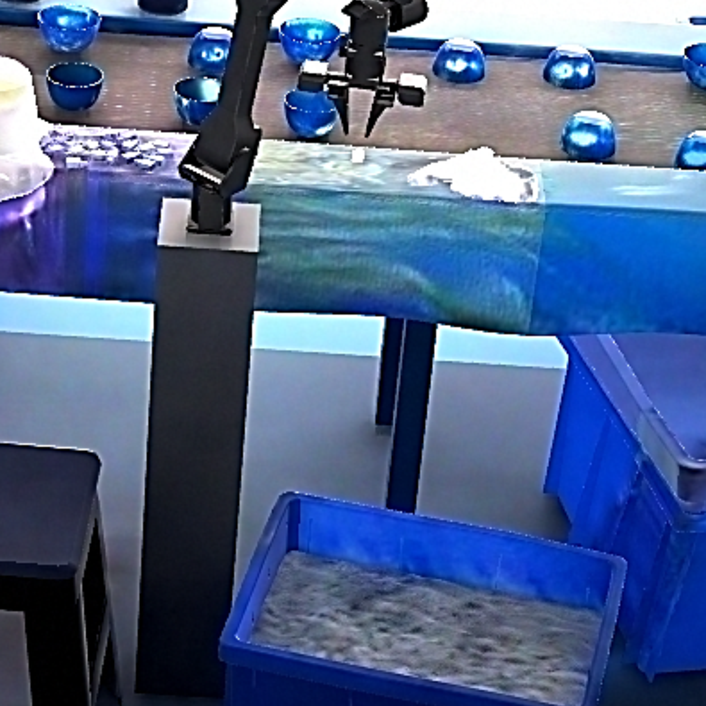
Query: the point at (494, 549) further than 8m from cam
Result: Nope
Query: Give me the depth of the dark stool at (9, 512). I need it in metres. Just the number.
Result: 3.41
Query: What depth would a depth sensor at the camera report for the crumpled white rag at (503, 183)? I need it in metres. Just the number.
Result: 3.62
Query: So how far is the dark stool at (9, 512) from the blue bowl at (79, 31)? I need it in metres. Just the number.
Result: 0.89
